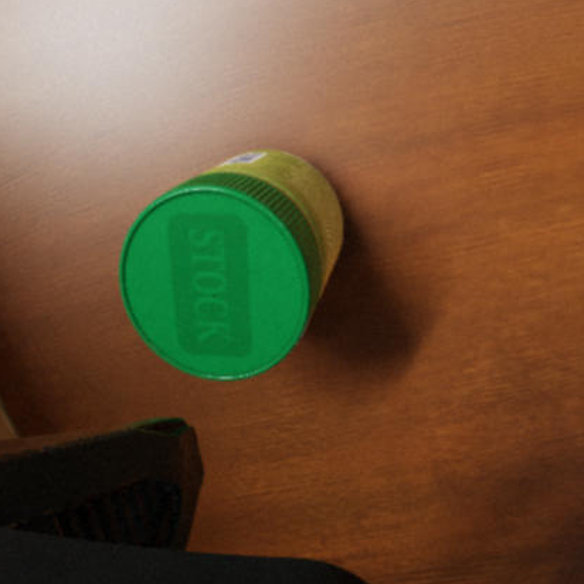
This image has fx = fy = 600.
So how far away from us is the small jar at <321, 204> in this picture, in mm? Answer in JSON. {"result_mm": 220}
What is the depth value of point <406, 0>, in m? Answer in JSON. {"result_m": 0.222}
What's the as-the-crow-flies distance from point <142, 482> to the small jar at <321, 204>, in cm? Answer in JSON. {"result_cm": 13.7}
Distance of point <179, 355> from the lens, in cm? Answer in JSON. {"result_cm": 20.2}
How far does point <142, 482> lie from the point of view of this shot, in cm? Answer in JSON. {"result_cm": 10.7}
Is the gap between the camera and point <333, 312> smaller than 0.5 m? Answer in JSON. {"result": true}
